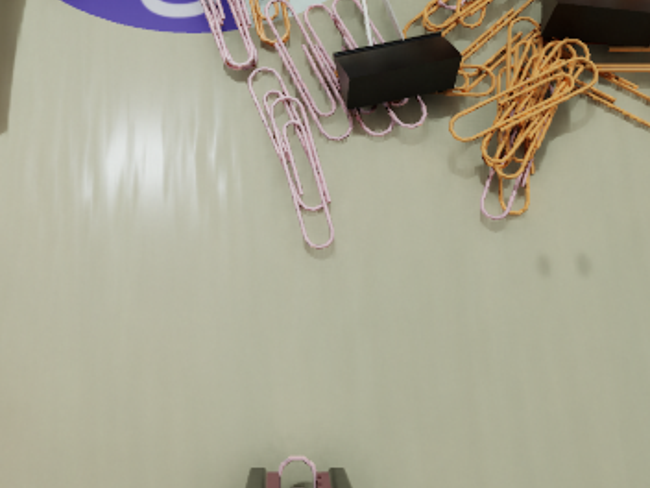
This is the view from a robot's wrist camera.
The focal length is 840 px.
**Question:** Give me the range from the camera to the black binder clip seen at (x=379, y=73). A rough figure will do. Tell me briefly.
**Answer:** Around 9 inches.

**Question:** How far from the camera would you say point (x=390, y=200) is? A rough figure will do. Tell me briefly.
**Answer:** I'd say 10 inches.

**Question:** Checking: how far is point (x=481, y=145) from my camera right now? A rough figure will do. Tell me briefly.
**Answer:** The camera is 10 inches from point (x=481, y=145).

